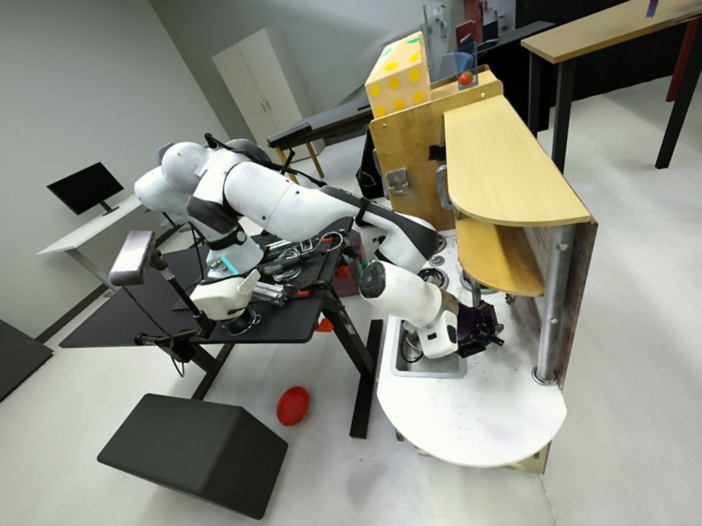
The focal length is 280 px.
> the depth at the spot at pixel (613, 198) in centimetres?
169.7 cm, roughly.
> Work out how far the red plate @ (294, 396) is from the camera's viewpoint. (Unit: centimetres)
About 138.6 cm.
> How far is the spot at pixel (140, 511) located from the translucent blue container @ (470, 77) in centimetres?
~214.4 cm
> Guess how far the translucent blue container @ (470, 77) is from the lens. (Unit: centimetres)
Roughly 83.4 cm.
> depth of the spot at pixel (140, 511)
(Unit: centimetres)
Looks like 124.2 cm.
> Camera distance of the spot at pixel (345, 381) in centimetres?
It's roughly 138.5 cm from the lens.
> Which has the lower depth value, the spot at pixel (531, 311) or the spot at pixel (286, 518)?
The spot at pixel (531, 311) sits closer.
